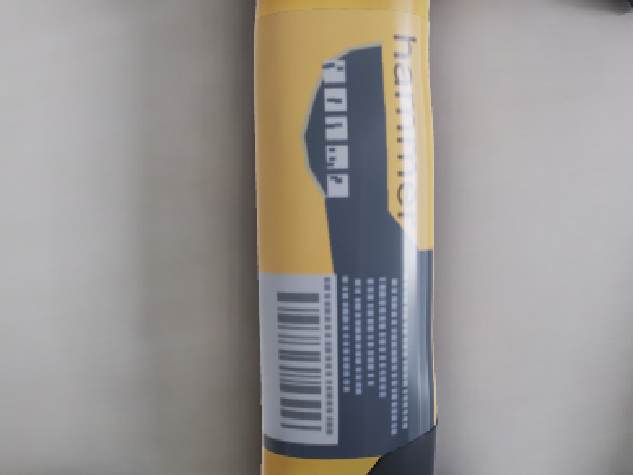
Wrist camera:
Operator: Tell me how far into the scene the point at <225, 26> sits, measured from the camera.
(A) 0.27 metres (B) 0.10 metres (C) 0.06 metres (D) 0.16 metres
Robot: B
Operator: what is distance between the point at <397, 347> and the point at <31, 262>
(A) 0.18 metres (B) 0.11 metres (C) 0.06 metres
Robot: C
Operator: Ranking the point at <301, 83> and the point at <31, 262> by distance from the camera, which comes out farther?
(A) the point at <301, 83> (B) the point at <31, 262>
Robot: B
